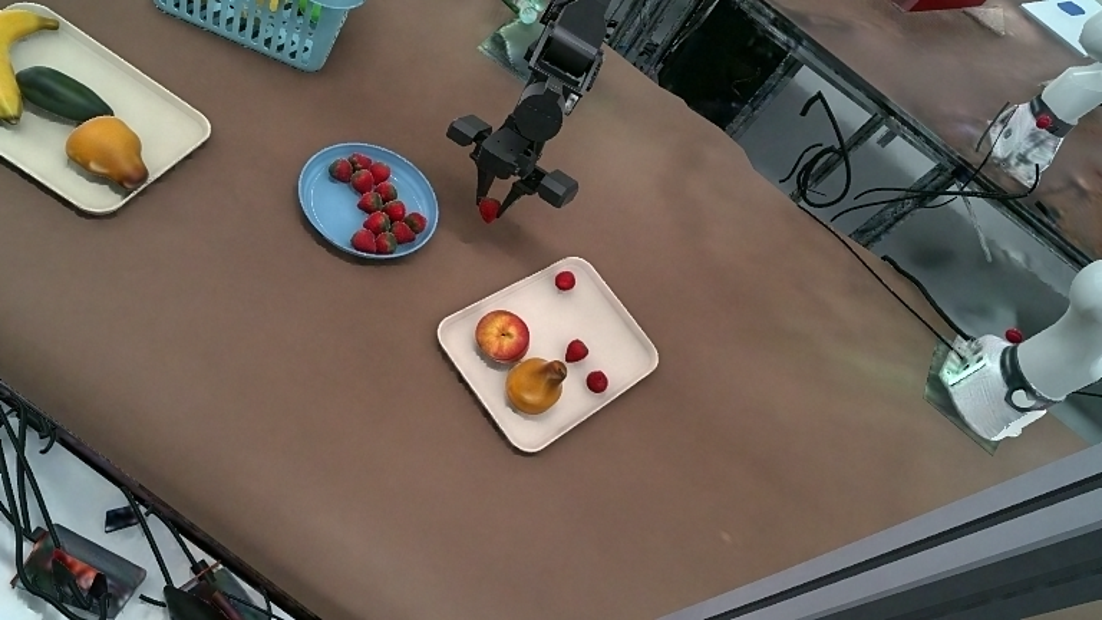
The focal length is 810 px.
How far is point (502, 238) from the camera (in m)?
1.250
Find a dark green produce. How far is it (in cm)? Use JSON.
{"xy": [85, 105], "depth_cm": 101.6}
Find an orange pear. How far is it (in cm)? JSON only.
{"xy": [89, 149], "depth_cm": 97.3}
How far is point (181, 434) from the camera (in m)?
0.911
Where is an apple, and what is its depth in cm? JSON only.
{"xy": [495, 335], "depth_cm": 109.0}
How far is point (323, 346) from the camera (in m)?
1.036
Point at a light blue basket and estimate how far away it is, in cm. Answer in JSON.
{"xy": [330, 19], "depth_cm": 115.7}
